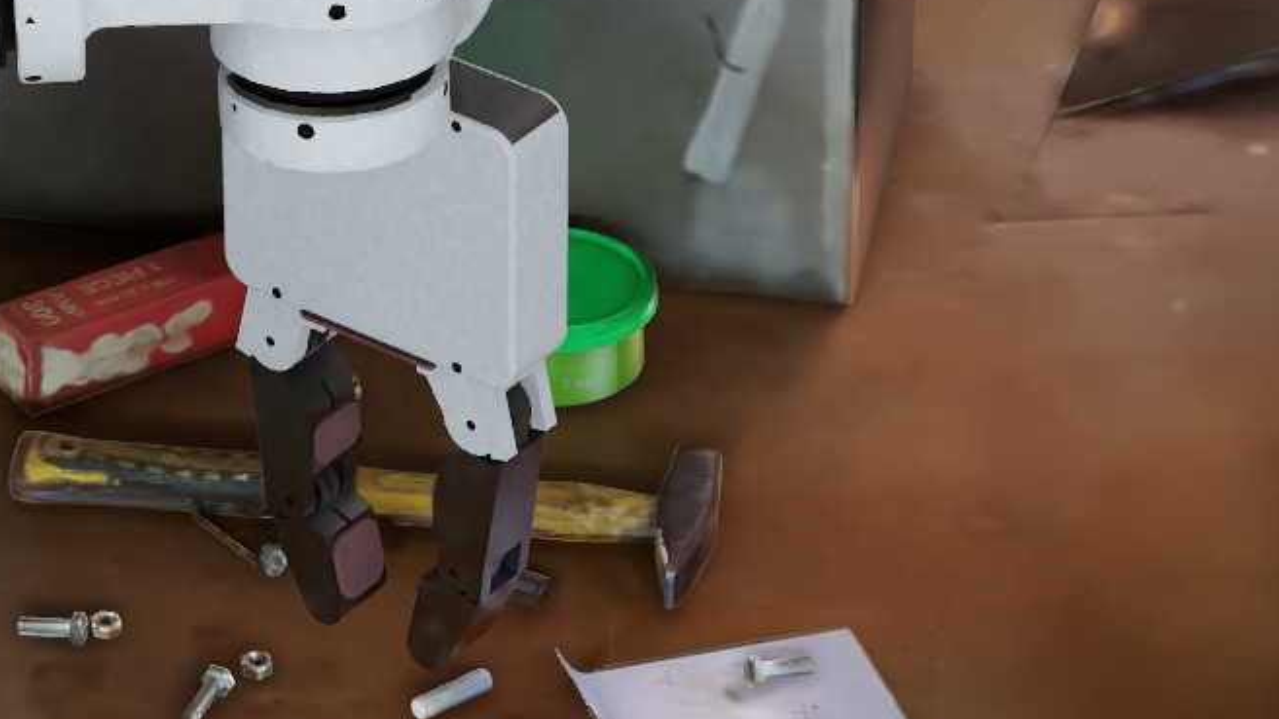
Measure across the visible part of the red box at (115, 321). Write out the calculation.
Real size ≈ 5.4 cm
Edges: (98, 271), (135, 379)
Size in pixels = sqrt((135 - 98)^2 + (379 - 271)^2) = 114 px
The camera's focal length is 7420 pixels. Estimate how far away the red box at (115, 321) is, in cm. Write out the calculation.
Depth = focal length * real size / size in pixels = 7420 * 5.4 / 114 = 351.5 cm
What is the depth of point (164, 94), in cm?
354.1
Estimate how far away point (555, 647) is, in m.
3.259
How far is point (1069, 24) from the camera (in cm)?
375.1
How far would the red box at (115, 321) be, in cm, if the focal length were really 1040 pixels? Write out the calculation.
Depth = focal length * real size / size in pixels = 1040 * 5.4 / 114 = 49.3 cm
